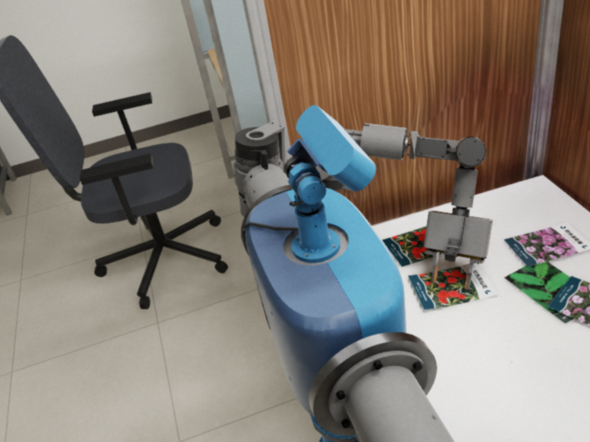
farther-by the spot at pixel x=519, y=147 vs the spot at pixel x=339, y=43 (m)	0.3
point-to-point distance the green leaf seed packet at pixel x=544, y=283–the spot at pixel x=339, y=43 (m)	0.7
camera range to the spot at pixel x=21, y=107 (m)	2.1
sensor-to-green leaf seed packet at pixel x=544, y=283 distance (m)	1.3
